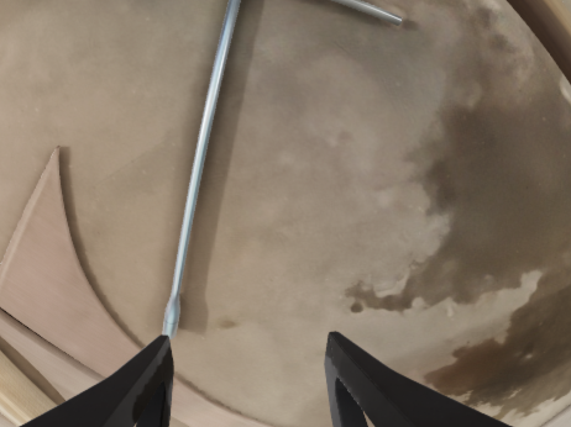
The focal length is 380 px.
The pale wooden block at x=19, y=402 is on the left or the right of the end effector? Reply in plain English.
To bring the tool in line with the pale wooden block, nudge it left.
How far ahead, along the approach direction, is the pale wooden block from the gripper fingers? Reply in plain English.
Ignoring sideways offset, the pale wooden block is ahead of the fingertips along the gripper's pointing direction by 18.2 cm.
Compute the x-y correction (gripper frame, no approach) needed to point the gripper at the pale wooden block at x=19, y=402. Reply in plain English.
To center the pale wooden block at x=19, y=402 on the tool axis, the gripper moves 28.8 cm to the left and 28.0 cm down.
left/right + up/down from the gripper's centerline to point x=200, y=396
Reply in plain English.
For a straight-on approach to point x=200, y=396, shift the end effector 4.6 cm to the left and 24.5 cm down.
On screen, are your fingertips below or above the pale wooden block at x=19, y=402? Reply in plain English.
In the picture, the fingertips are above the pale wooden block at x=19, y=402.
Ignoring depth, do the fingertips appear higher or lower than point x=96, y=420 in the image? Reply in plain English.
The fingertips are higher in the image.
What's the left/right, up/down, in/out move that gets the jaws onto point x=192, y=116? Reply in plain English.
The arm brings its fingertips to point x=192, y=116 by translating the gripper 3.4 cm to the left, 5.2 cm up and 16.4 cm forward.
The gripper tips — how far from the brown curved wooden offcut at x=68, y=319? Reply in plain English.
From the end effector fingertips to the brown curved wooden offcut at x=68, y=319 it is 29.4 cm.
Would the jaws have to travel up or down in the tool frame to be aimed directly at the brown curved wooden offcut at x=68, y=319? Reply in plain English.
In gripper coordinates, the vertical direction toward the brown curved wooden offcut at x=68, y=319 is down.
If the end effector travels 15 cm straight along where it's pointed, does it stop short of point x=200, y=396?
yep
